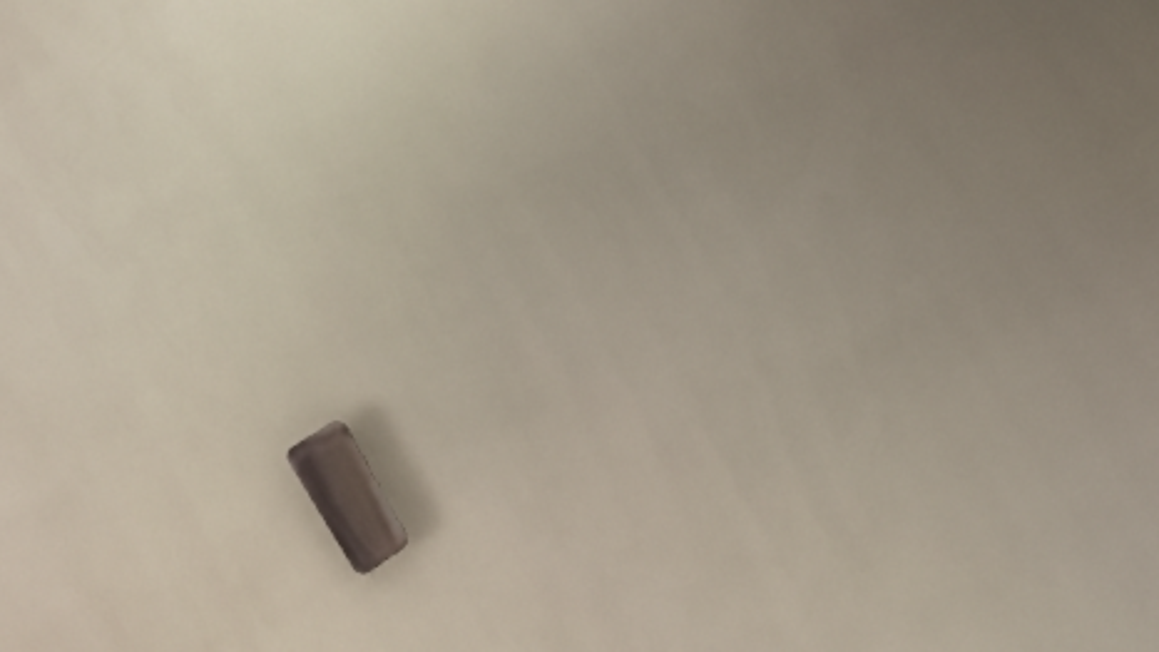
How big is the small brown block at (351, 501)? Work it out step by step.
Real size ~ 2.0 cm
Edge pixels: (312, 435), (387, 559)
Apparent size = sqrt((387 - 312)**2 + (559 - 435)**2) = 145 px
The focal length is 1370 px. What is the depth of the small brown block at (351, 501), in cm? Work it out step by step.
Distance from the camera = focal length * real size / apparent size = 1370 * 2.0 / 145 = 18.9 cm
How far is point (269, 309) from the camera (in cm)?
19.4
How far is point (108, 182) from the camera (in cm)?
19.9
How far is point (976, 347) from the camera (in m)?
0.188
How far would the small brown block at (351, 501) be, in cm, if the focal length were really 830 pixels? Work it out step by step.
Distance from the camera = focal length * real size / apparent size = 830 * 2.0 / 145 = 11.4 cm
